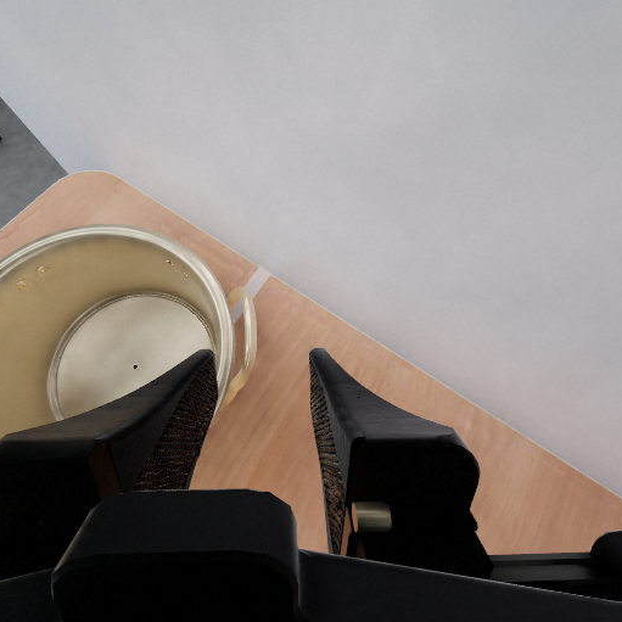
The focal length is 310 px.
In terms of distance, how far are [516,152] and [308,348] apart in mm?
187

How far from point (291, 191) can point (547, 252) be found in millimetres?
111

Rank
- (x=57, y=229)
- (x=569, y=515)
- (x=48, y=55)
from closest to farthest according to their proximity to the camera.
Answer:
(x=48, y=55) < (x=569, y=515) < (x=57, y=229)

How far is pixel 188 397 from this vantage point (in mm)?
90

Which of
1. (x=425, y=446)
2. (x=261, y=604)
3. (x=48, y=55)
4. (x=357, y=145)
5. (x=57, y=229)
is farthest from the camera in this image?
(x=57, y=229)

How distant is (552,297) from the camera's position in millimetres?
123

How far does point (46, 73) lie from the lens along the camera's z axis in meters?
0.200

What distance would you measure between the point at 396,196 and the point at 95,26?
155 mm

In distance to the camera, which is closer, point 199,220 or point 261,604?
point 261,604

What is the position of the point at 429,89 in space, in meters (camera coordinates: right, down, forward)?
(0.032, -0.060, 0.088)

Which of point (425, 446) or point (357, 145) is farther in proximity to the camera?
point (357, 145)

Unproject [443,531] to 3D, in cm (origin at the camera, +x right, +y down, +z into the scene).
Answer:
(2.4, 4.1, 5.6)

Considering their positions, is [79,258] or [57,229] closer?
[79,258]

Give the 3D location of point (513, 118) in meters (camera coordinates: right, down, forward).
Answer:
(0.051, -0.049, 0.083)

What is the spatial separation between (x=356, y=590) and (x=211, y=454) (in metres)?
0.214

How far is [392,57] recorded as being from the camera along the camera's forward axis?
0.086 m

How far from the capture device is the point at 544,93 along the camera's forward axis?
0.076m

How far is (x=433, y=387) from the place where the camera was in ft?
0.823

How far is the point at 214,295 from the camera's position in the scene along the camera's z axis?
0.597 feet

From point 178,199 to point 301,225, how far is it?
13.0 centimetres

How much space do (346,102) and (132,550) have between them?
0.121m

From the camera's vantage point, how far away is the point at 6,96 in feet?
0.910

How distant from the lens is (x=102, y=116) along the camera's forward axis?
8.06 inches
